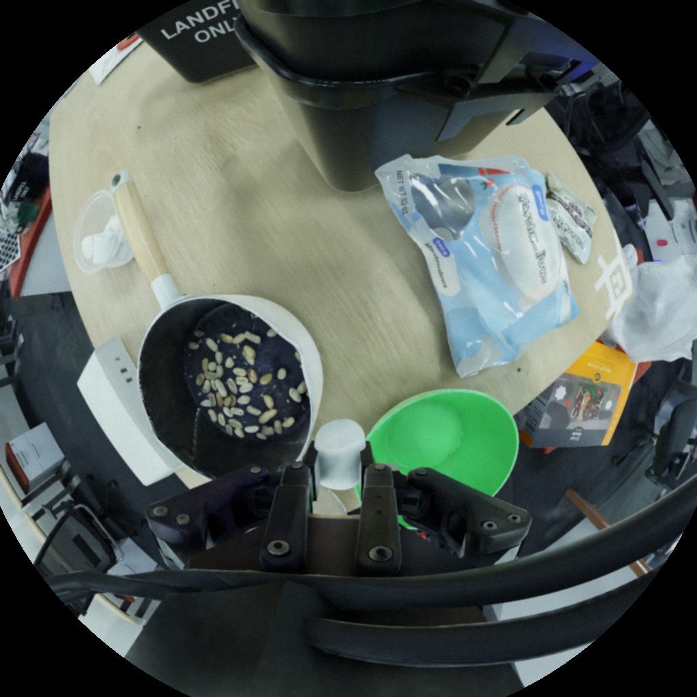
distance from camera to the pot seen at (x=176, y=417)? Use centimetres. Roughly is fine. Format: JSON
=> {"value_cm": 22}
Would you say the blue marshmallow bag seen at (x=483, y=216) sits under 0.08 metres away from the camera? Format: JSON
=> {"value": false}
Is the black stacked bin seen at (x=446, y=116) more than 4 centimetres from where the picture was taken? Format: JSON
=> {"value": true}
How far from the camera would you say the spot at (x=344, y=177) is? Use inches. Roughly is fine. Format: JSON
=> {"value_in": 7}
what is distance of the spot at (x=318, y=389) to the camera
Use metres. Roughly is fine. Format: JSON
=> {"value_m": 0.21}
